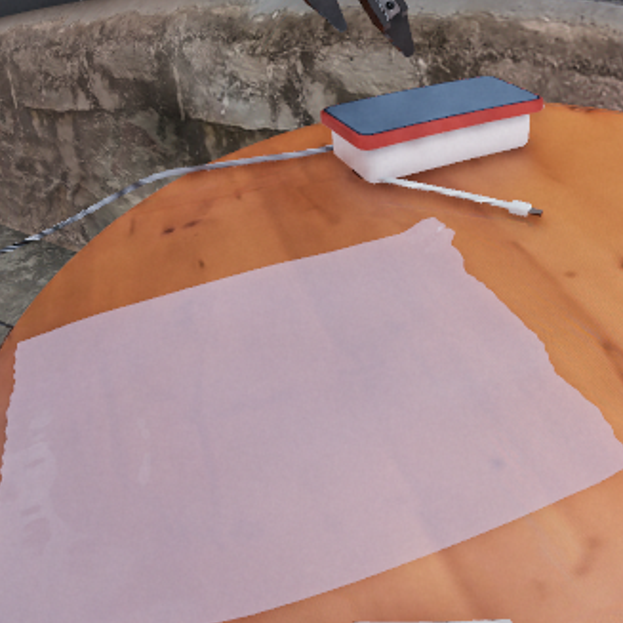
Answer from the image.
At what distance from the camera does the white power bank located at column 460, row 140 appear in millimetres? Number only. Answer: 419
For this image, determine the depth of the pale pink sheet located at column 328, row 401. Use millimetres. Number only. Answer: 261
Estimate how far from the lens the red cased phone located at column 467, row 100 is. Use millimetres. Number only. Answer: 430
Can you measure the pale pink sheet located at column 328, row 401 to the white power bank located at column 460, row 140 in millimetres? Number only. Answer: 251
